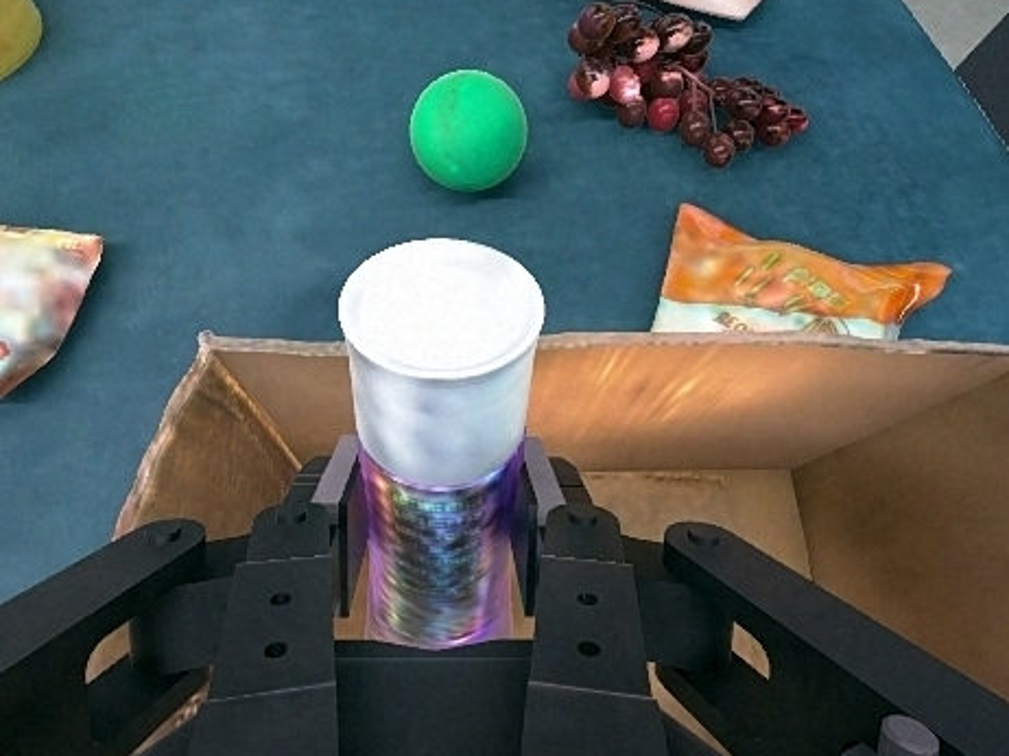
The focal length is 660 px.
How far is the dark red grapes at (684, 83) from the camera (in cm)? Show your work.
True size ≈ 14.6 cm
Edges: (570, 32), (793, 133)
Apparent size = √((793 - 570)² + (133 - 32)²) = 245 px
Depth = focal length · true size / apparent size = 660 · 14.6 / 245 = 39.3 cm
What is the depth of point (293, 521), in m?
0.106
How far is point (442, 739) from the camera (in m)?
0.066
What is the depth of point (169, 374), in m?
0.326
